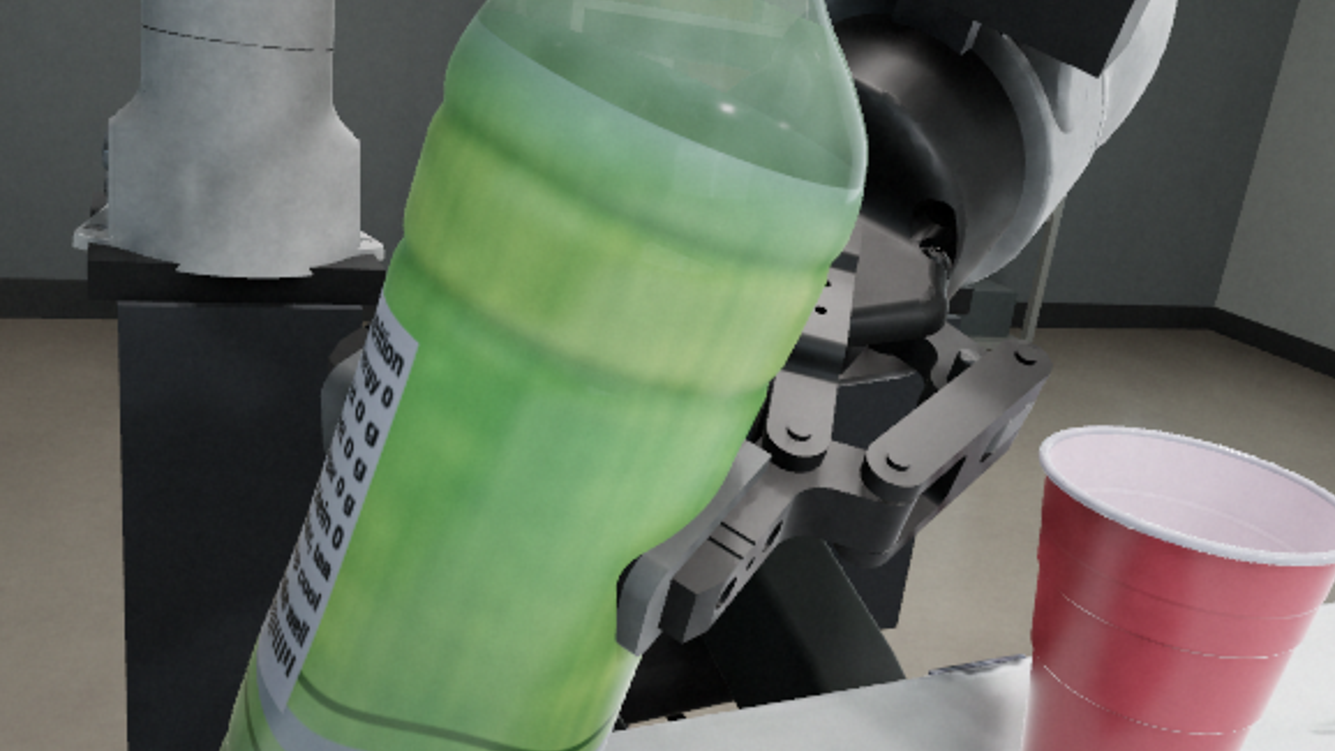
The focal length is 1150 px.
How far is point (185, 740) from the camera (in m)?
0.801
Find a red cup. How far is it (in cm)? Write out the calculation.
Position in the image: (1109, 745)
Edges: (1037, 574), (1267, 704)
Apparent span = sqrt((1267 - 1037)**2 + (704 - 574)**2) = 264 px
True span ~ 7.2 cm
Depth = focal length * true span / apparent span = 1150 * 7.2 / 264 = 31.4 cm
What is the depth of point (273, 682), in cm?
19.1
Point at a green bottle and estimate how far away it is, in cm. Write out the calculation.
Position in the image: (453, 735)
Edges: (356, 369), (684, 526)
Apparent span = sqrt((684 - 356)**2 + (526 - 369)**2) = 364 px
True span ~ 5.7 cm
Depth = focal length * true span / apparent span = 1150 * 5.7 / 364 = 18.0 cm
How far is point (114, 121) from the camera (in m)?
0.706
